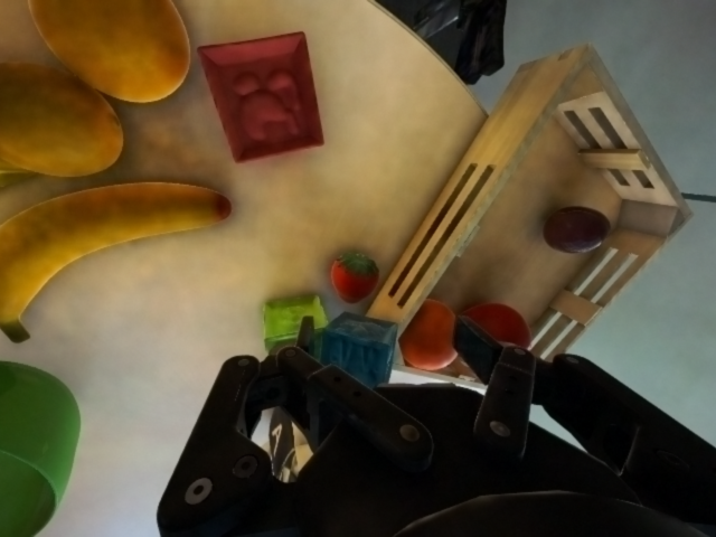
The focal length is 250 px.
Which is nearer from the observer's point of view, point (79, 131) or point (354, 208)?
point (79, 131)

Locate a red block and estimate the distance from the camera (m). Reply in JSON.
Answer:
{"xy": [280, 84], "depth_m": 0.134}

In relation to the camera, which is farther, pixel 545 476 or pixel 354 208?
pixel 354 208

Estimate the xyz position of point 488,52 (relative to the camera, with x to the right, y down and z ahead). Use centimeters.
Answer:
(14.5, -24.7, 30.0)

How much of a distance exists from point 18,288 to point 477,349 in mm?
282

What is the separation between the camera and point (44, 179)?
0.488 ft

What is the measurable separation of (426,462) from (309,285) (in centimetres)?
20.2

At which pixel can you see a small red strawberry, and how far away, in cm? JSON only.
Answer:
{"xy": [359, 281], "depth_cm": 21.8}

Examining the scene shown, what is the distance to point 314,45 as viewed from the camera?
0.173 meters

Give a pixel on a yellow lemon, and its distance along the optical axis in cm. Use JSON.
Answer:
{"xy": [11, 107], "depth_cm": 10.1}

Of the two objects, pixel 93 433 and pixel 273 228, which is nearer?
pixel 273 228

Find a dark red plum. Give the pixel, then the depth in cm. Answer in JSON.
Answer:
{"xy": [571, 220], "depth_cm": 28.1}

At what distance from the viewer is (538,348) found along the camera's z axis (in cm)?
39.0

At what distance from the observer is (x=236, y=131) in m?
0.135

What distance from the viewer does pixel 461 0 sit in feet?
0.976

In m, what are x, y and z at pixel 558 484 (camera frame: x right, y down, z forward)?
(0.048, 0.052, 0.065)

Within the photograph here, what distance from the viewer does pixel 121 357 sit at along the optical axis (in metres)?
0.215

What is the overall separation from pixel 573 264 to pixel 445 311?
242 mm

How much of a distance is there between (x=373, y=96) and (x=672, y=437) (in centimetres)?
23.4

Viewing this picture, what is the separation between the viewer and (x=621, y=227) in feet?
1.195

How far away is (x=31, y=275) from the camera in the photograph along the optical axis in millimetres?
142

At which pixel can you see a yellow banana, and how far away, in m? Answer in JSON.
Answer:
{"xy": [13, 280], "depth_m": 0.138}
